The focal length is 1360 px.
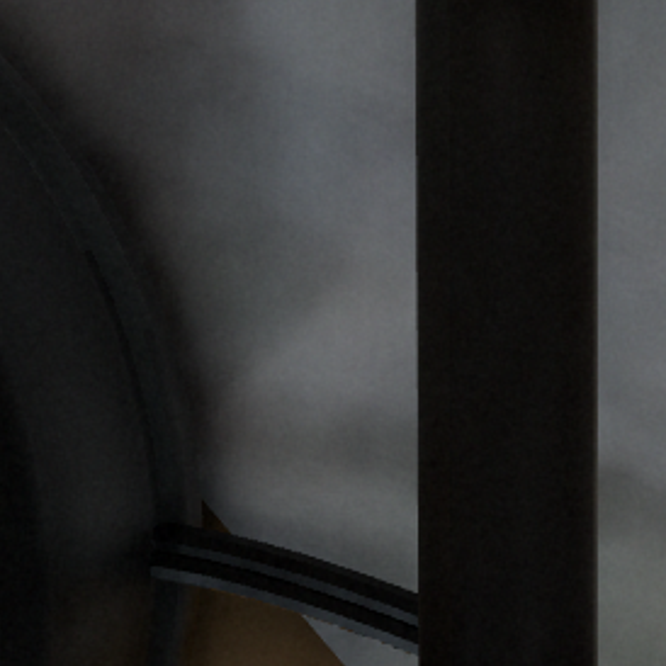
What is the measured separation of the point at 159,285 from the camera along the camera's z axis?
0.592 feet

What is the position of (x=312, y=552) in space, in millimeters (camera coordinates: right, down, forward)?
(-3, 29, 180)

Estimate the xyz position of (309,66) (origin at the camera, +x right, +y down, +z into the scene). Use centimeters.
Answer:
(-0.3, -3.4, 17.6)

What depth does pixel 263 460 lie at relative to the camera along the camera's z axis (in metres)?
0.180

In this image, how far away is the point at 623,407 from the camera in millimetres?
175

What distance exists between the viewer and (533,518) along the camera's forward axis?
8.5 centimetres

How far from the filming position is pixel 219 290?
0.589ft

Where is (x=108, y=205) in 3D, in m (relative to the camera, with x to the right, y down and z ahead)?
(-0.028, -0.016, 0.178)

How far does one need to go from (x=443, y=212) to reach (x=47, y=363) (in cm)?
7.1

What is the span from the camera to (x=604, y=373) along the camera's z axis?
17.5 cm

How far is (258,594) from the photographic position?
0.544ft

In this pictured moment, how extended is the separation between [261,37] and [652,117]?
51mm

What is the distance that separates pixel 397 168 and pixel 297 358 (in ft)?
0.091

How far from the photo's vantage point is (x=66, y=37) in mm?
180

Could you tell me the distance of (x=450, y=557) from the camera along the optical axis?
0.285 feet
